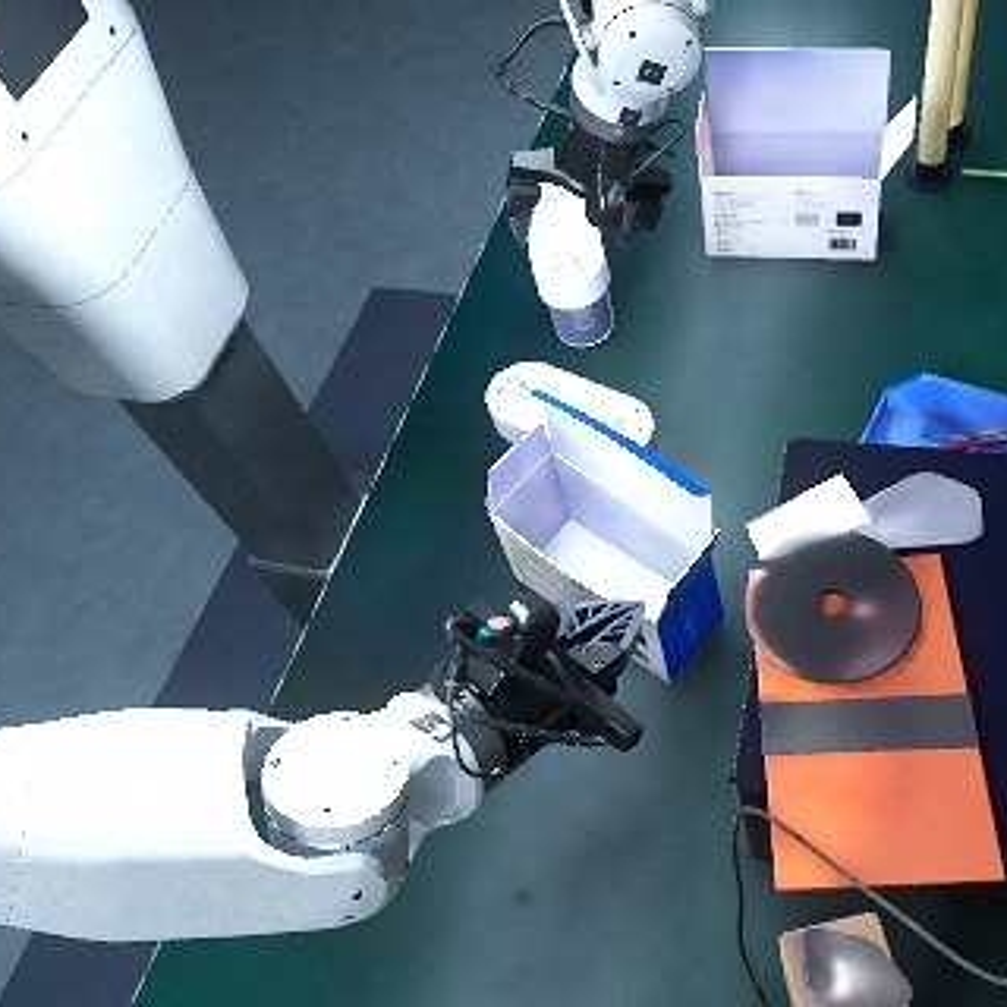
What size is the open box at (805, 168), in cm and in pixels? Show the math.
True size ~ 19.5 cm
Endpoints: (805, 47), (805, 257)
Size in pixels = 257 - 47 = 210 px
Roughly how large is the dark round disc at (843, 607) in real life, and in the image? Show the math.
True size ~ 11.0 cm
Endpoints: (746, 607), (922, 607)
Size in pixels = 922 - 746 = 176 px
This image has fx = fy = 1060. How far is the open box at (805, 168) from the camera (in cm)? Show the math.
Distance from the camera = focal length * true size / size in pixels = 1060 * 19.5 / 210 = 98.4 cm
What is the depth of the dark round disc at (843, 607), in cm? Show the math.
Distance from the camera = focal length * true size / size in pixels = 1060 * 11.0 / 176 = 66.2 cm
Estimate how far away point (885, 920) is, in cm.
72.4
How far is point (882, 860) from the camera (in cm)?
59.4
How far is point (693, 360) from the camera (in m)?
1.028
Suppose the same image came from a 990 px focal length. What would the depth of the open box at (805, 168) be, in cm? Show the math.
Distance from the camera = focal length * true size / size in pixels = 990 * 19.5 / 210 = 91.9 cm
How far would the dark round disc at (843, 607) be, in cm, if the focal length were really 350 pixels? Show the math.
Distance from the camera = focal length * true size / size in pixels = 350 * 11.0 / 176 = 21.9 cm
